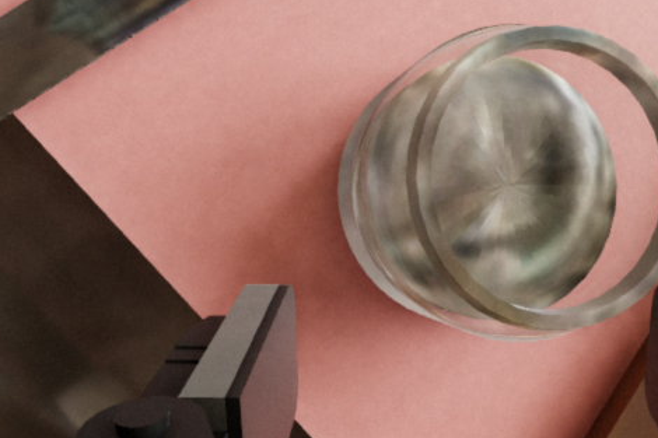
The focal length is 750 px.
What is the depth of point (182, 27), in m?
0.203
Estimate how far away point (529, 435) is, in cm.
22.6
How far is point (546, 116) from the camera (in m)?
0.197
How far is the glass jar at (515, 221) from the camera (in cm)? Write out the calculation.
Real size ~ 7.0 cm
Endpoints: (515, 23), (515, 341)
Size in the image = 341 - 23 = 318 px
Distance = focal length * real size / size in the image = 750 * 7.0 / 318 = 16.5 cm
